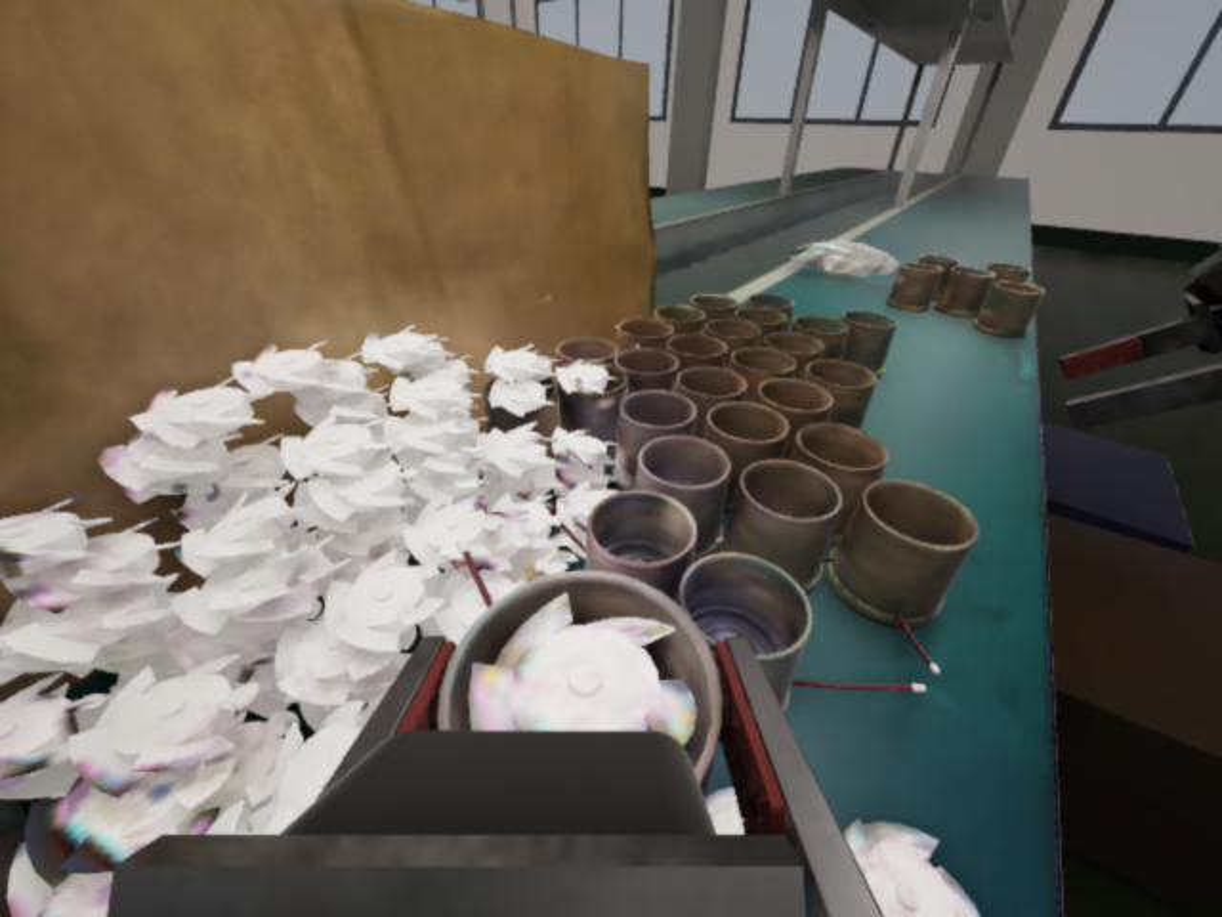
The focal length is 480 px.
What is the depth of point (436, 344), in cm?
34.1
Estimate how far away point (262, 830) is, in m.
0.158
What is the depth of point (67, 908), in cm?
13.7
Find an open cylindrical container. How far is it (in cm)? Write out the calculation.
Position in the image: (902, 574)
Endpoints: (881, 624), (921, 483)
Span in the image = √((921 - 881)² + (624 - 483)²) = 147 px
Physical span ≈ 8.5 cm
Depth = focal length × physical span / span in the image = 480 × 8.5 / 147 = 27.8 cm
